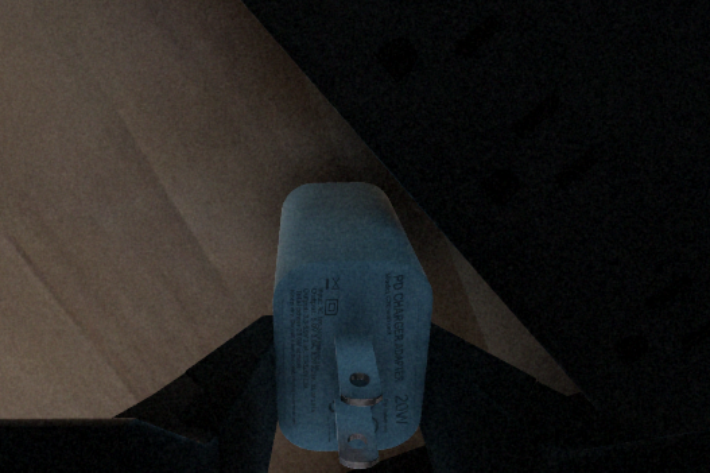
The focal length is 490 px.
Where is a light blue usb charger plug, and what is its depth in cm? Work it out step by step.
Position in the image: (361, 316)
Edge pixels: (273, 325), (431, 325)
Size in the image = 431 - 273 = 158 px
Real size ~ 2.8 cm
Distance = focal length * real size / size in the image = 490 * 2.8 / 158 = 8.7 cm
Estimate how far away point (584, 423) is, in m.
0.06
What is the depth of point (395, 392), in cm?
9.2
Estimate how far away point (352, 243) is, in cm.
8.8
